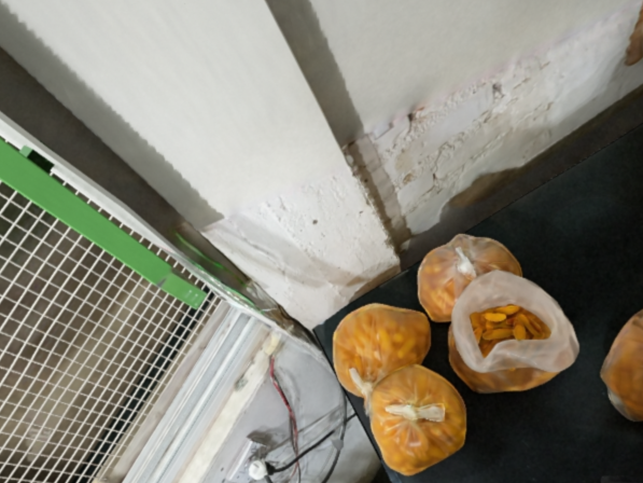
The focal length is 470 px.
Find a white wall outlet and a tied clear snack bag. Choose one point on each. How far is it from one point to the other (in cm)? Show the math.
White wall outlet: pixel (247, 463), depth ≈ 102.5 cm
Tied clear snack bag: pixel (415, 417), depth ≈ 69.1 cm
Offset across the image ≈ 32.7 cm
Depth offset = 102.5 - 69.1 = 33.4 cm
Total distance = sqrt(offset across the image^2 + depth offset^2) = sqrt(32.7^2 + 33.4^2) = 46.7 cm
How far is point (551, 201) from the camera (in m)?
0.862
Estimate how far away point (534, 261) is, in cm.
82.8
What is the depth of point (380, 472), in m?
1.762
